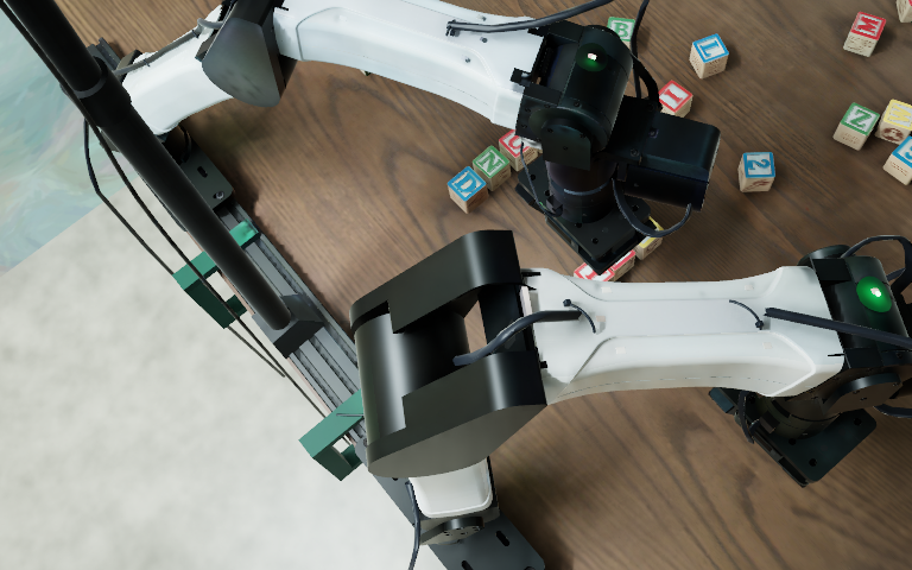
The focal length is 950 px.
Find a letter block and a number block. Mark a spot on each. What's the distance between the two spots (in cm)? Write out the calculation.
Letter block: pixel (462, 190), depth ≈ 99.1 cm
Number block: pixel (760, 169), depth ≈ 96.3 cm
Gap in the image plane ≈ 30.3 cm
Depth gap = 99.1 - 96.3 = 2.8 cm
Straight-line distance = √(gap in the image plane² + depth gap²) = √(30.3² + 2.8²) = 30.4 cm
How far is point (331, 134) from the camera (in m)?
1.071
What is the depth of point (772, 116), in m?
1.017
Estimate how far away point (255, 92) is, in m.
0.723
